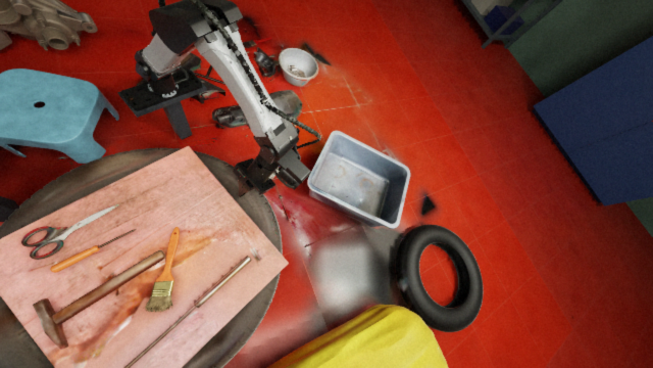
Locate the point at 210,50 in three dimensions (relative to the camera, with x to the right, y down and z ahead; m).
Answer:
(-0.183, -0.211, 0.353)

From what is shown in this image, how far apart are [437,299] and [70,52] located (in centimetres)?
176.5

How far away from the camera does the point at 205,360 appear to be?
1.605 feet

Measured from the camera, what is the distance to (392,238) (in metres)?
1.004

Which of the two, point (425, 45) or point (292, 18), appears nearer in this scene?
point (292, 18)

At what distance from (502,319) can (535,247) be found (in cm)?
52.9

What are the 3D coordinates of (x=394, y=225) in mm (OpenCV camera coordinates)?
(264, 161, 868)

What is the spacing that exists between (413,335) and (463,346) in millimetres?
507

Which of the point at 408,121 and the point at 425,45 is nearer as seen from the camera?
the point at 408,121

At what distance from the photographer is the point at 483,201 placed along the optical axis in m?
1.288

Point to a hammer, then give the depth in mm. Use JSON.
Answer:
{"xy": [55, 327], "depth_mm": 421}

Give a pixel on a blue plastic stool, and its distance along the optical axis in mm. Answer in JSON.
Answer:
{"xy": [61, 95], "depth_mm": 673}

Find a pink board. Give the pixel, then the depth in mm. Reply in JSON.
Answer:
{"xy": [200, 248], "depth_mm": 557}

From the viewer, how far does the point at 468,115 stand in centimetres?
157.5

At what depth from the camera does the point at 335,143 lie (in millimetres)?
1005

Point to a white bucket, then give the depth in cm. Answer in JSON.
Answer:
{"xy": [309, 69], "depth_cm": 117.6}

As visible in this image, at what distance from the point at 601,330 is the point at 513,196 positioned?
805 mm

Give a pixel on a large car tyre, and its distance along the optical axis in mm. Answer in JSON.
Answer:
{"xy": [69, 183], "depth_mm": 528}

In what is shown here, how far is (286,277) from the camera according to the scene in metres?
0.803

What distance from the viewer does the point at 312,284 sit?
32.40 inches

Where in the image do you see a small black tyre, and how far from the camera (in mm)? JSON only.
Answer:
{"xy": [410, 243], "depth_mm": 928}

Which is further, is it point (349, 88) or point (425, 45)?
point (425, 45)

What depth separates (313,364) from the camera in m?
0.563
